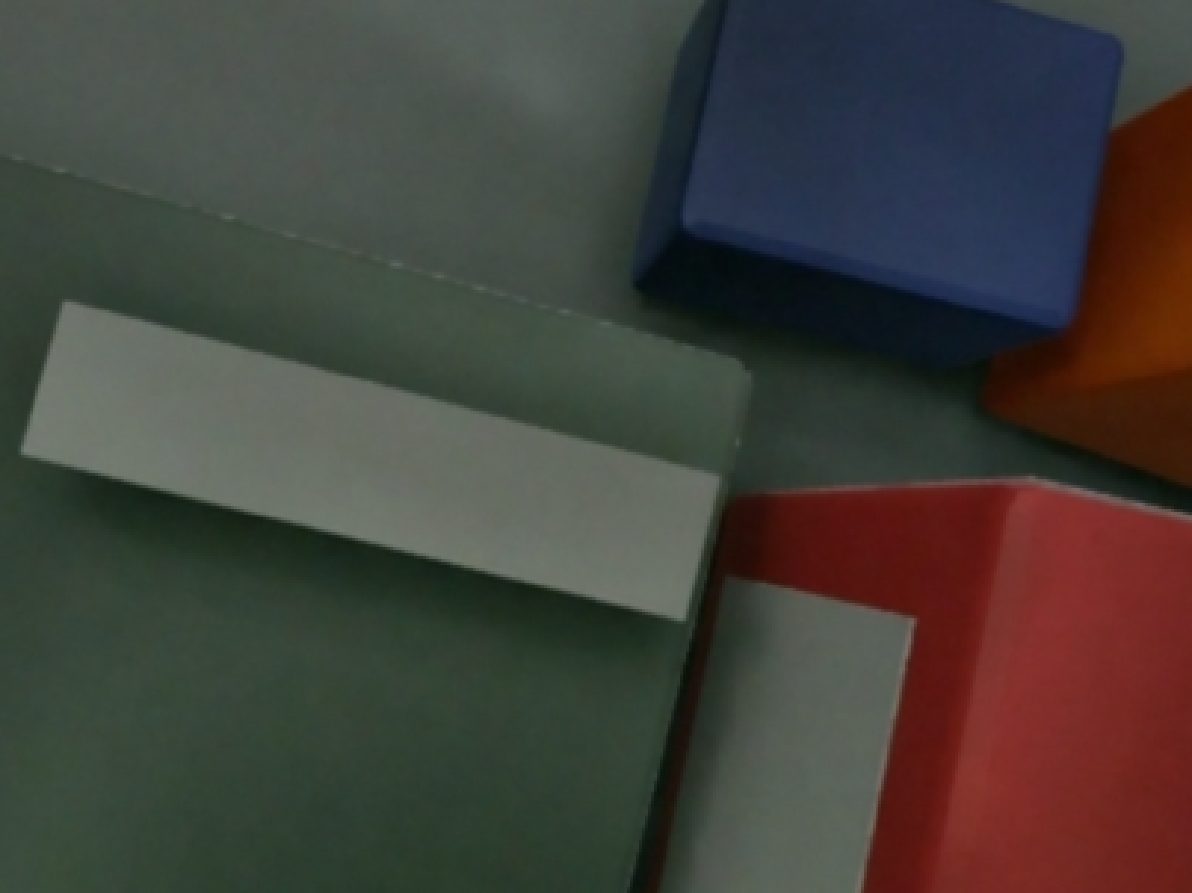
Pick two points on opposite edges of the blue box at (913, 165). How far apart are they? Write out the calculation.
Physical span ≈ 4.5 cm
Edge pixels: (665, 104), (1094, 210)
Span in pixels = √((1094 − 665)² + (210 − 104)²) = 442 px
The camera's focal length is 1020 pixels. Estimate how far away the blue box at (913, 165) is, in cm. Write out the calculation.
Distance = focal length × physical span ÷ span in pixels = 1020 × 4.5 ÷ 442 = 10.4 cm
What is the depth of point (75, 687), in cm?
8.5
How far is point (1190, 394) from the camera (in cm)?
9.5
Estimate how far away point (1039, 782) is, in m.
0.061
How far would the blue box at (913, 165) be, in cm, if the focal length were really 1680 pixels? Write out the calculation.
Distance = focal length × physical span ÷ span in pixels = 1680 × 4.5 ÷ 442 = 17.1 cm
